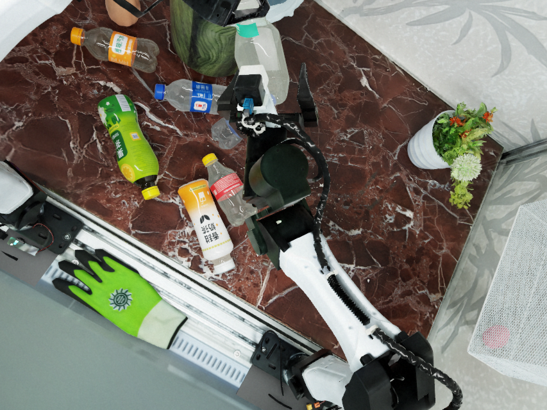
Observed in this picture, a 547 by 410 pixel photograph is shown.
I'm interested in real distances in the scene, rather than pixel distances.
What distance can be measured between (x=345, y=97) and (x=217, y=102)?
479 millimetres

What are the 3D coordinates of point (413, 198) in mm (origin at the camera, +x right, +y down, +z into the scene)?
(346, -17, 992)

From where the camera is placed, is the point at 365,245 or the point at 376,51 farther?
the point at 376,51

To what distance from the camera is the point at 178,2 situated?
2.244 ft

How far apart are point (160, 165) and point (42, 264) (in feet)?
0.913

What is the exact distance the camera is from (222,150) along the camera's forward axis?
864mm

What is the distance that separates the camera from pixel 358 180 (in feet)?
3.126

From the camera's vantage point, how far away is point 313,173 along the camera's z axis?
92.0cm

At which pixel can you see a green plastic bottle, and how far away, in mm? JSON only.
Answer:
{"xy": [127, 144], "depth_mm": 745}

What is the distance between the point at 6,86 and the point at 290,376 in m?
0.766

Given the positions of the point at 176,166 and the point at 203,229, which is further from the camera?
the point at 176,166

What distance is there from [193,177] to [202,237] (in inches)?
5.38

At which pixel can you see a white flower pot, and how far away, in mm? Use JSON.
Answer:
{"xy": [444, 143], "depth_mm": 886}

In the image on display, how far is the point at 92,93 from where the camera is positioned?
80.3 cm

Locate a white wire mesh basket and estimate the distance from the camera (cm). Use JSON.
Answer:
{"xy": [493, 365], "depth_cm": 73.9}

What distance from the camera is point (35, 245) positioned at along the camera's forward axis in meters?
0.732

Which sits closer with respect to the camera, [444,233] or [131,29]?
[131,29]

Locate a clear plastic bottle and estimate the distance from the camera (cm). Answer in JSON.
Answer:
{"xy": [112, 46], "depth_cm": 77.1}

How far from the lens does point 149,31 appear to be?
0.855m

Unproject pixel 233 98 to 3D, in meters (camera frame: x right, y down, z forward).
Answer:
(-0.058, -0.154, 0.589)

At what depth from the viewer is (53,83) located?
78.4 centimetres
